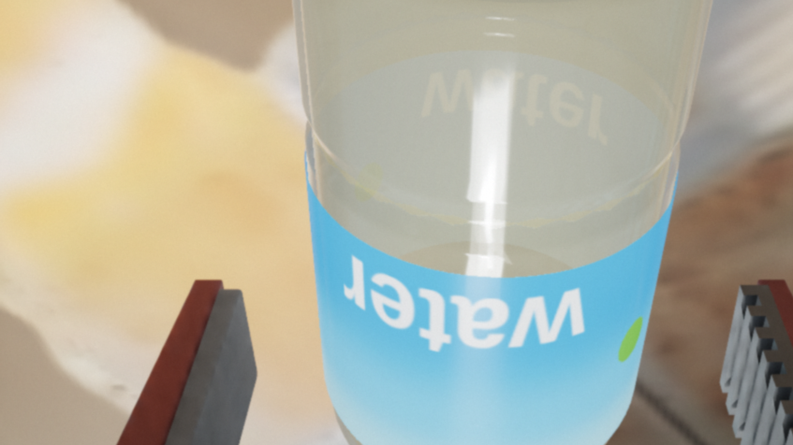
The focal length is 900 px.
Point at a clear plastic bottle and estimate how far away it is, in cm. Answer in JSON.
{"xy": [506, 126], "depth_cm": 10.5}
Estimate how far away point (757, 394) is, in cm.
11.7
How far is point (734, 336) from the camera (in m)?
0.128
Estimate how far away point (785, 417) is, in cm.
10.7
